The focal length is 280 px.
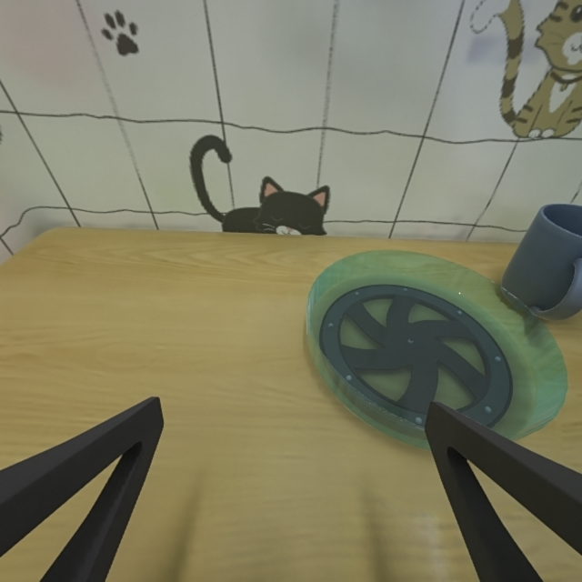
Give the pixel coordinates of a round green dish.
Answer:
(375,305)

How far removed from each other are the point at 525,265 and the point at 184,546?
14.89 inches

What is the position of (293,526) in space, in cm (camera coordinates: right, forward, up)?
(0.1, 17.0, -14.4)

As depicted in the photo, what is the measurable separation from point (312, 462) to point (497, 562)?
0.458 ft

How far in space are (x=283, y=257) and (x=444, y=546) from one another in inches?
12.16

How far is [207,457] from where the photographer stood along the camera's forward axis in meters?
0.196

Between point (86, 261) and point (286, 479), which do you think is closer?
point (286, 479)

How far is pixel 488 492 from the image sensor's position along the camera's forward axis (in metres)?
0.187

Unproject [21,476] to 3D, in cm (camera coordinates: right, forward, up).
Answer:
(-5.4, 5.6, -3.7)

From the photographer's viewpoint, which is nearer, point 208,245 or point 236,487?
point 236,487

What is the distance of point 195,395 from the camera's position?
230 millimetres

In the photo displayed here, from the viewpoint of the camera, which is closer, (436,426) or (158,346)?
(436,426)

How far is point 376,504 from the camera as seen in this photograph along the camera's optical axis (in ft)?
0.589

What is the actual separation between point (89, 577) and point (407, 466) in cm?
19.1

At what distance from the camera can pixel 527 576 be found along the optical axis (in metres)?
0.070

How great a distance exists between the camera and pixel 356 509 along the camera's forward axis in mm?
177

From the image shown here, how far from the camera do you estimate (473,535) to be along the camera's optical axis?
7.8 centimetres

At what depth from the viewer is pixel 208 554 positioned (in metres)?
0.159
